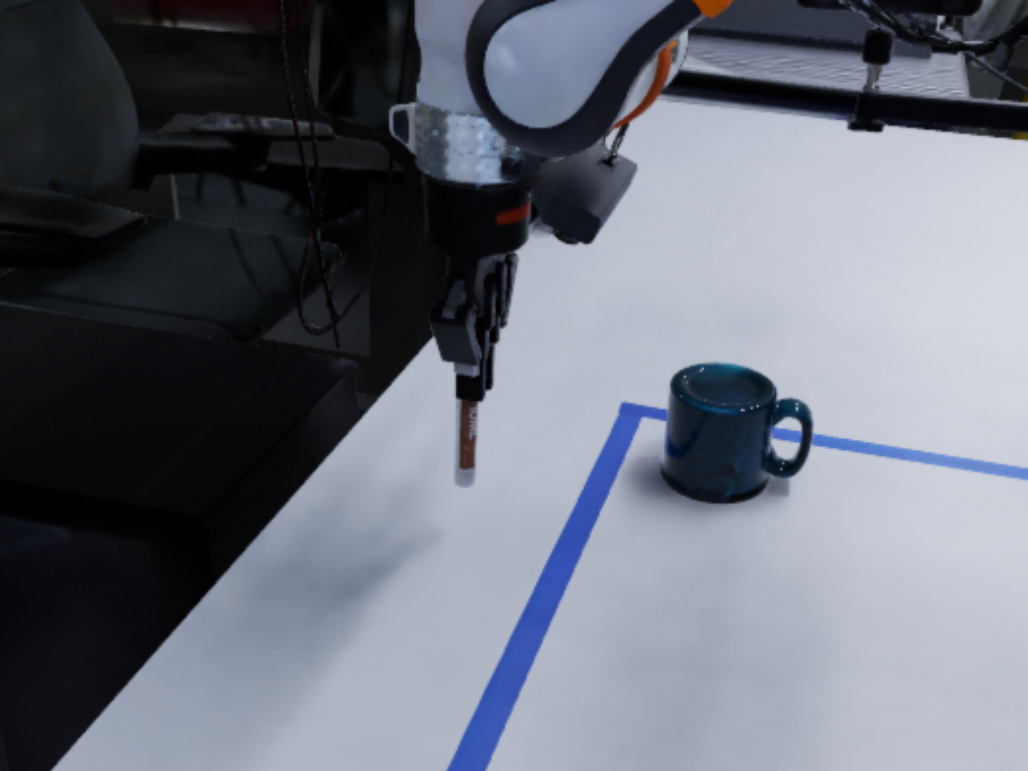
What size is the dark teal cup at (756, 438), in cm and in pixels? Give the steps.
Real size: about 12.9 cm
Endpoints: (666, 426), (811, 446)
Size in the image = sqrt((811 - 666)^2 + (446 - 426)^2) = 146 px
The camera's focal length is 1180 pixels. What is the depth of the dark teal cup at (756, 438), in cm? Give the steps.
Distance = focal length * real size / size in the image = 1180 * 12.9 / 146 = 104.3 cm
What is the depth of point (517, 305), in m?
1.400
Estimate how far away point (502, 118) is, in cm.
67.3
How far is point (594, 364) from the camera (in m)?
1.274
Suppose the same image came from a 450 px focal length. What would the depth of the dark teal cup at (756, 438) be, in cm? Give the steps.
Distance = focal length * real size / size in the image = 450 * 12.9 / 146 = 39.8 cm
